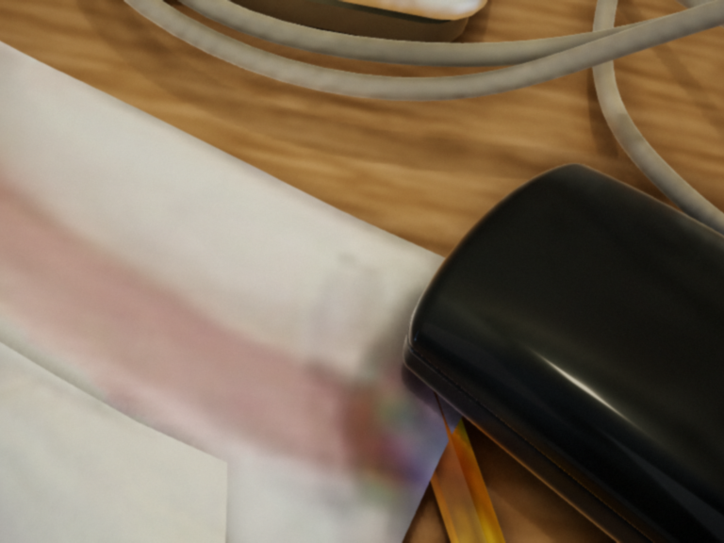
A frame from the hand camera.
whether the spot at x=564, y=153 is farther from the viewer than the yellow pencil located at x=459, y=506 Yes
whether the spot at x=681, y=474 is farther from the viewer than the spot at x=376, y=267 No
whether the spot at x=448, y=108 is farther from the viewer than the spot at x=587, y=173 Yes
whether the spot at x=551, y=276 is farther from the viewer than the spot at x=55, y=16 No
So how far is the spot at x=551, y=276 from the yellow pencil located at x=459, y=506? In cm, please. Approximately 3.8 cm
